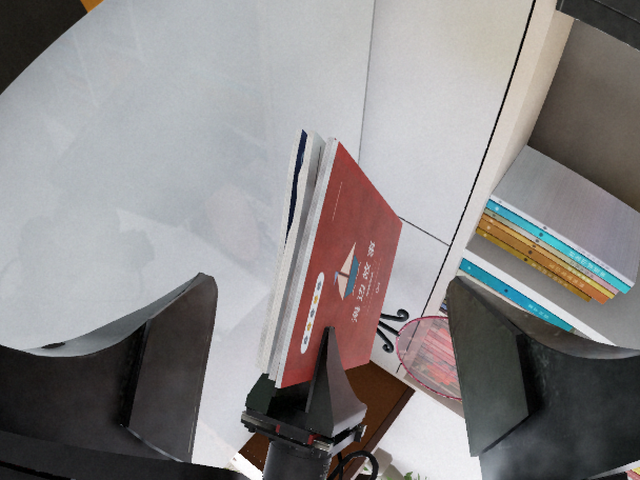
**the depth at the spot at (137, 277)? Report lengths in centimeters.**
Its depth is about 34.5 cm.

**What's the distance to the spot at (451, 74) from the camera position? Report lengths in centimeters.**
The spot at (451, 74) sits about 42.1 cm away.

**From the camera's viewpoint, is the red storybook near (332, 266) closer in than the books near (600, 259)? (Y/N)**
Y

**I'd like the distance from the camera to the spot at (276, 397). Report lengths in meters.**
The spot at (276, 397) sits about 0.314 m away.

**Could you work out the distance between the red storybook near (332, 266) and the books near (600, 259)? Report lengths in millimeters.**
376 mm

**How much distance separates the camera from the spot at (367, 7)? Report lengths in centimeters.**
It's roughly 41.6 cm from the lens.

